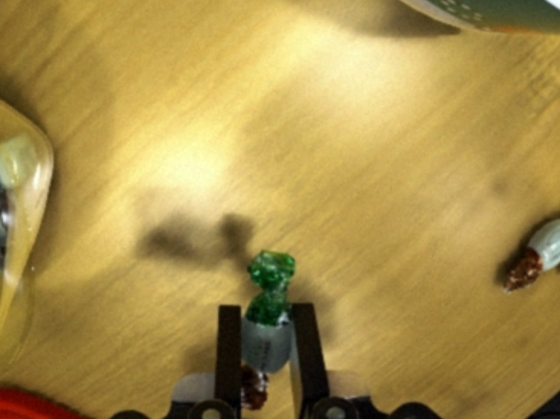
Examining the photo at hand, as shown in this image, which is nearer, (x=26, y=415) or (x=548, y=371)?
(x=26, y=415)

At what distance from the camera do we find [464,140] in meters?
0.164

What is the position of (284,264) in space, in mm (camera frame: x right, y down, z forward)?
(1, 17, 128)

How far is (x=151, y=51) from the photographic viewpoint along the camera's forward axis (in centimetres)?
14.2

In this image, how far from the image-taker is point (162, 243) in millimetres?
167

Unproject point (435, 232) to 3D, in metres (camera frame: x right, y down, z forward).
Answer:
(0.068, 0.011, 0.177)

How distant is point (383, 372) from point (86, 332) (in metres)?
0.146

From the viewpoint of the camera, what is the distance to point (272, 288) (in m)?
0.127

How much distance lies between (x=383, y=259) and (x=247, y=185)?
2.64 inches

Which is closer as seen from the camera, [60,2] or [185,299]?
[60,2]

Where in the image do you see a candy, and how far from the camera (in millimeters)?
(275, 323), 130 millimeters

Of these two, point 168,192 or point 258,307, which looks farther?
point 168,192

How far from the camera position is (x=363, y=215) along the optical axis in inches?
6.72

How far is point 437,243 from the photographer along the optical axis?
0.586 ft

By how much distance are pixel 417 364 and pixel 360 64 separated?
14.9cm

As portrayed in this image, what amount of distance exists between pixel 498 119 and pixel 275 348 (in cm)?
12.8

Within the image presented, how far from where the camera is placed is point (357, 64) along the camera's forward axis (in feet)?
0.493

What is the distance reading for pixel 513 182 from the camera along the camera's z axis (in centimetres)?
17.3
